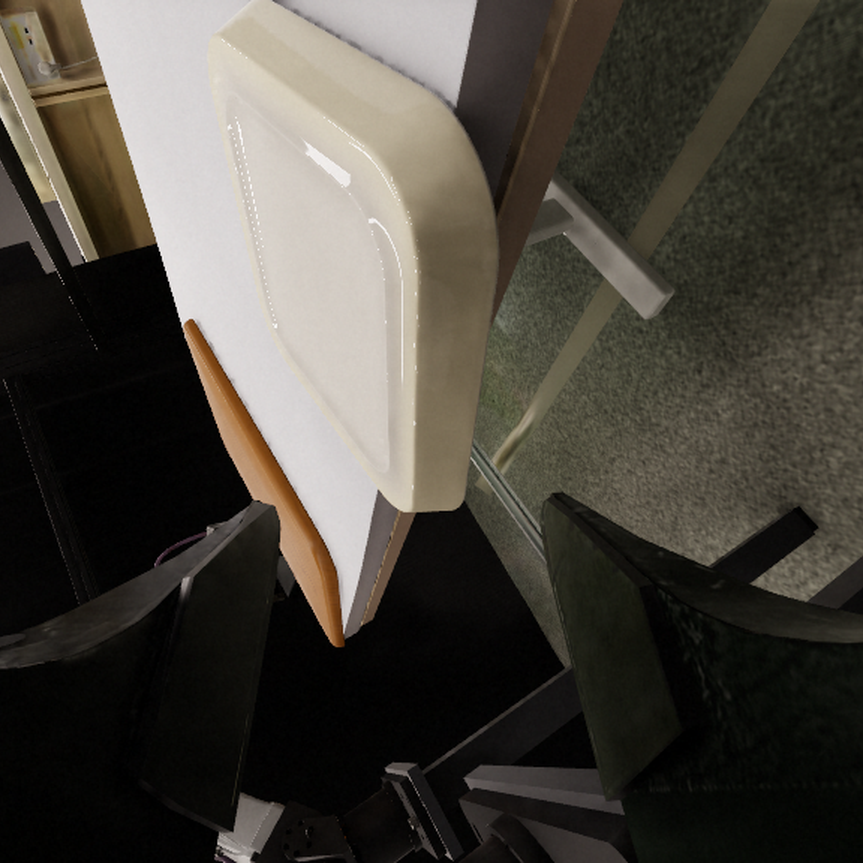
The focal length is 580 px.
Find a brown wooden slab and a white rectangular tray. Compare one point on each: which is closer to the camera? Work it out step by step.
Brown wooden slab: pixel (243, 436), depth ≈ 59.6 cm
White rectangular tray: pixel (351, 303), depth ≈ 17.5 cm
Depths: 17.5 < 59.6
Closer to the camera: white rectangular tray
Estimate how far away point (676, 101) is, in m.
0.758
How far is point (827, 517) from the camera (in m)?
0.810
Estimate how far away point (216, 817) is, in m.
0.100
